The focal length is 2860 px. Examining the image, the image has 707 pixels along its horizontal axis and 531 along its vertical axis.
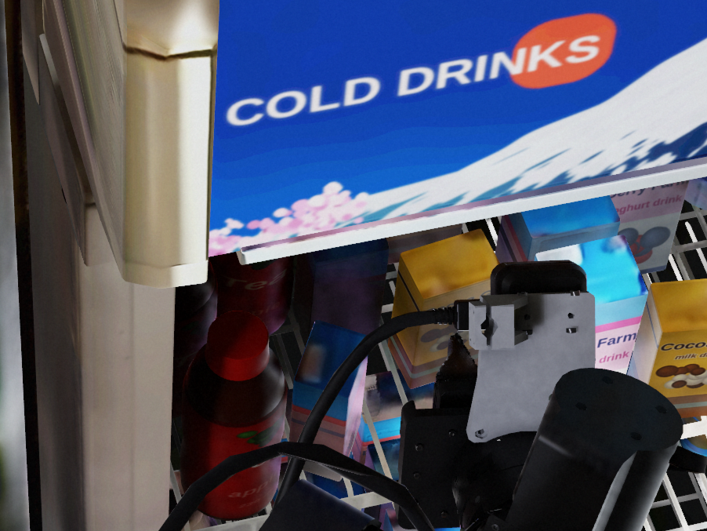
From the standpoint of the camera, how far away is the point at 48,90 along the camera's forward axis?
1.186 metres

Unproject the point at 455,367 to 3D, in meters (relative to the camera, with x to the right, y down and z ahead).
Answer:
(0.047, 0.047, 1.326)

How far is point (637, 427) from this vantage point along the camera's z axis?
1.187m

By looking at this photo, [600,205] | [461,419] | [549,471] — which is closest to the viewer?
[549,471]

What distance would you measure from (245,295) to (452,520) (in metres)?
0.202

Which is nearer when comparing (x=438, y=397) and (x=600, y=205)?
(x=438, y=397)

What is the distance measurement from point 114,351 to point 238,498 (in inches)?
7.79

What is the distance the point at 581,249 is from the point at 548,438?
10.05 inches

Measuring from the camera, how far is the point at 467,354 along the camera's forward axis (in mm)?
1350

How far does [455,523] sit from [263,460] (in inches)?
16.36

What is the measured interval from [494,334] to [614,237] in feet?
0.614

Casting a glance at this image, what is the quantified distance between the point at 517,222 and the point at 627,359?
90mm

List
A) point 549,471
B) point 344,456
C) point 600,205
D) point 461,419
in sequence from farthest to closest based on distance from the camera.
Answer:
point 600,205 > point 461,419 > point 549,471 > point 344,456

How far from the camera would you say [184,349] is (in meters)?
1.418

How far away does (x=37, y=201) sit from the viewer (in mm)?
1298

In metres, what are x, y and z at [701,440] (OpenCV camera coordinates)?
(0.200, 0.100, 1.640)

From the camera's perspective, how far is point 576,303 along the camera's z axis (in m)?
1.273

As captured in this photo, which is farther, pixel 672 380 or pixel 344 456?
pixel 672 380

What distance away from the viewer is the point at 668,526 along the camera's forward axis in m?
2.182

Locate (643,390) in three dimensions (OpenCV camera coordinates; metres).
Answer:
(0.123, 0.053, 1.213)

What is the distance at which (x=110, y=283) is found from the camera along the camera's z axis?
47.19 inches

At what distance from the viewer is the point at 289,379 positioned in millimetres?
1673

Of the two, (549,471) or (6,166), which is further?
(549,471)
